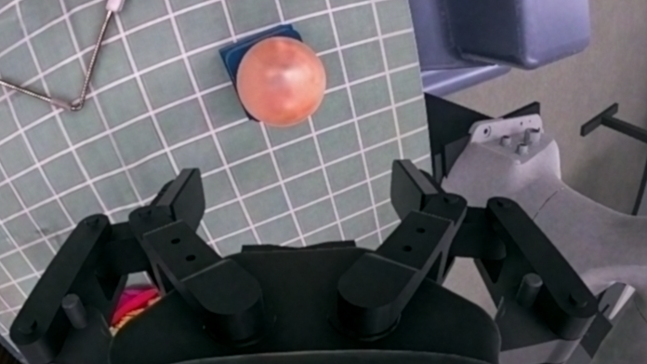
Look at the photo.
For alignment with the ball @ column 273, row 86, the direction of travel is left.
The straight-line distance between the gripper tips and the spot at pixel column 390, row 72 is 23.8 cm.
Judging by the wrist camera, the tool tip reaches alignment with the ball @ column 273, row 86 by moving up.
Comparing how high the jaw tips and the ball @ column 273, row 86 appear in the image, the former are lower.
